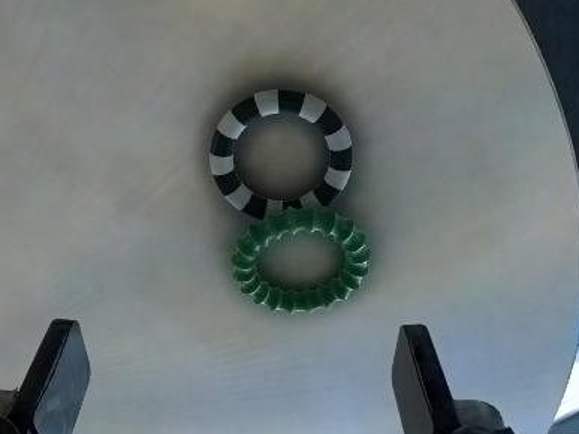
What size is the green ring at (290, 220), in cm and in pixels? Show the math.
Actual span ≈ 6.2 cm
Edges: (233, 264), (371, 254)
Span in the image = √((371 - 233)² + (264 - 254)²) = 138 px
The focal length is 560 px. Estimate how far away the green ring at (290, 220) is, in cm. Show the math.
Distance = focal length × actual span / span in the image = 560 × 6.2 / 138 = 25.2 cm
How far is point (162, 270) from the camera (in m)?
0.265
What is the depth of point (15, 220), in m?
0.258
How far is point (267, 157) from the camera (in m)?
0.243
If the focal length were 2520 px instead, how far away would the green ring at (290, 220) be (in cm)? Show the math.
Distance = focal length × actual span / span in the image = 2520 × 6.2 / 138 = 113.2 cm
